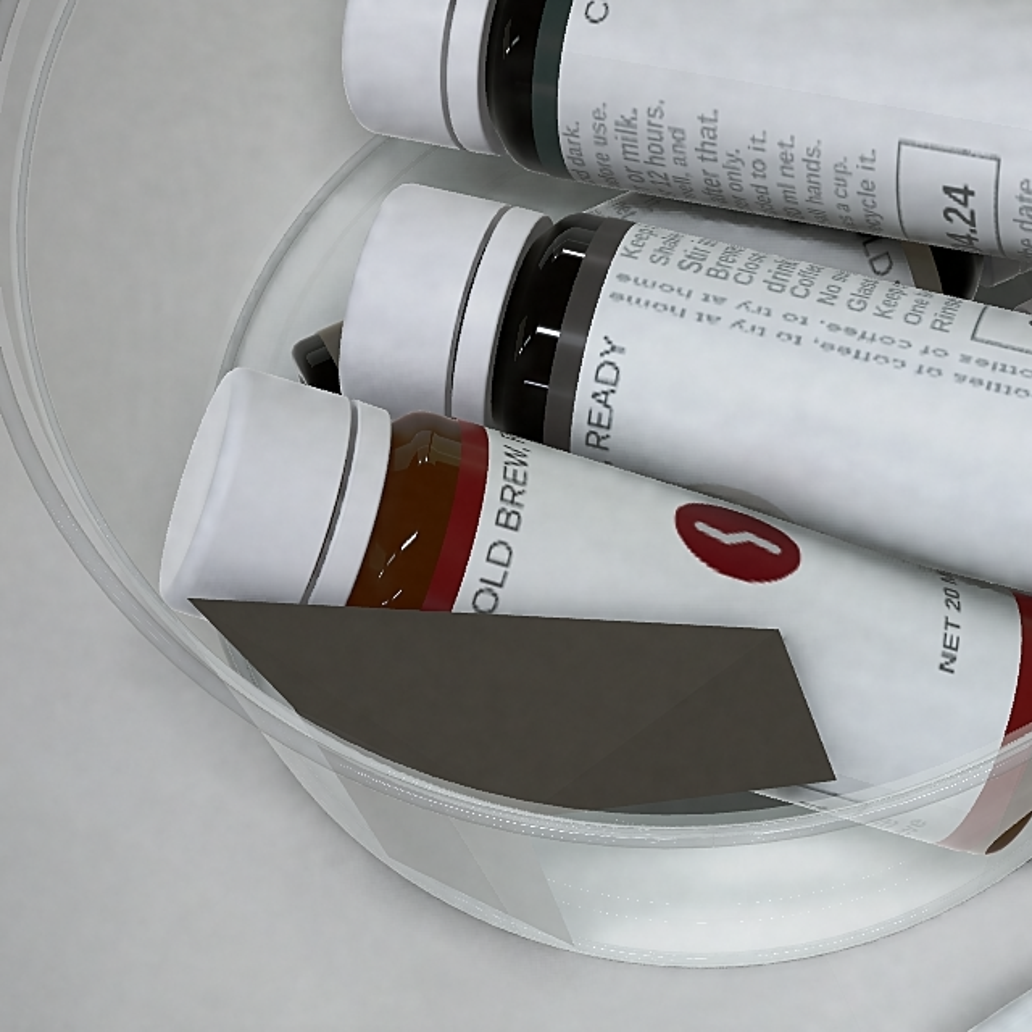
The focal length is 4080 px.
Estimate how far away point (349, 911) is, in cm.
38.7
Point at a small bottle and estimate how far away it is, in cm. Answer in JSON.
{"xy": [815, 382], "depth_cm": 35.3}
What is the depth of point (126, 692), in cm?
39.5
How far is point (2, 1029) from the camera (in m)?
0.38
